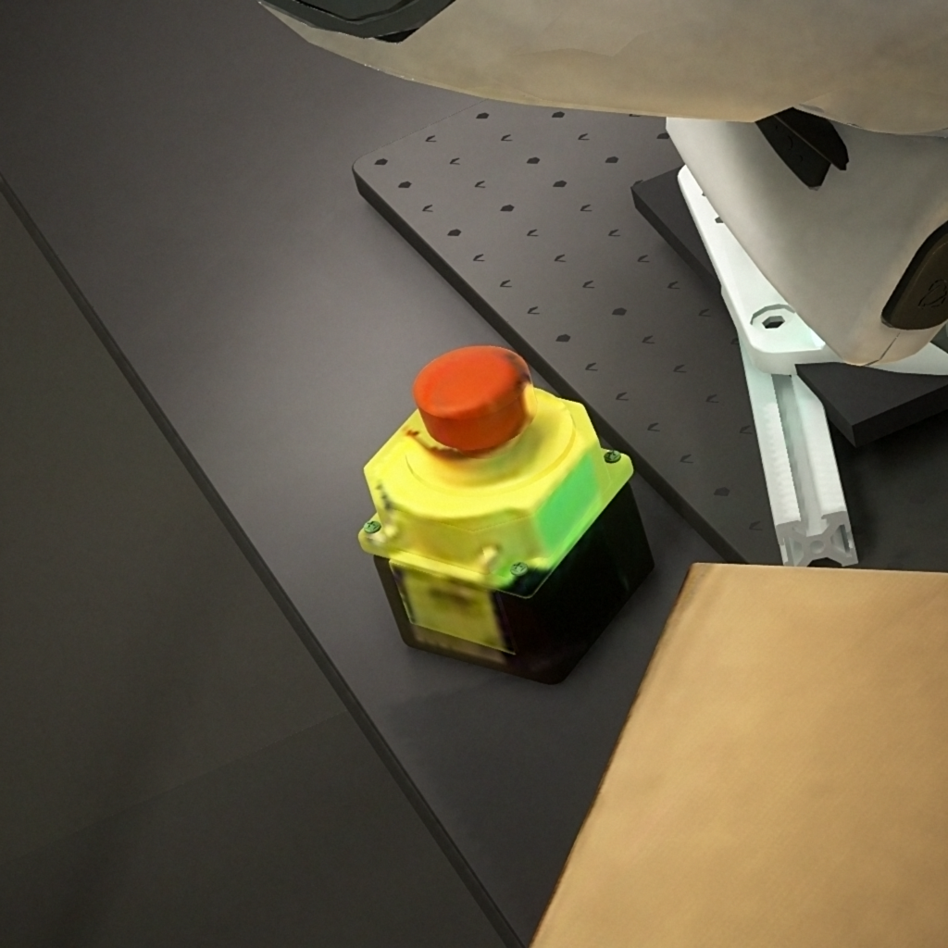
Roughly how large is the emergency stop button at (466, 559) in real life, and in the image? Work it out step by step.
True span ~ 10.8 cm
Opposite edges: (402, 640), (585, 409)
Span in the image = sqrt((585 - 402)**2 + (640 - 409)**2) = 295 px
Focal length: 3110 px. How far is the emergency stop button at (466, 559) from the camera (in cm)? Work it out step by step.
Depth = focal length * true span / span in the image = 3110 * 10.8 / 295 = 113.9 cm
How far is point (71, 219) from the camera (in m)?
1.44
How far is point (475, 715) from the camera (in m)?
1.08
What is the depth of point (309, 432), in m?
1.25
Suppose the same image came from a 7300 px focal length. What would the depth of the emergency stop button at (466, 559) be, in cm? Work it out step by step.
Depth = focal length * true span / span in the image = 7300 * 10.8 / 295 = 267.3 cm
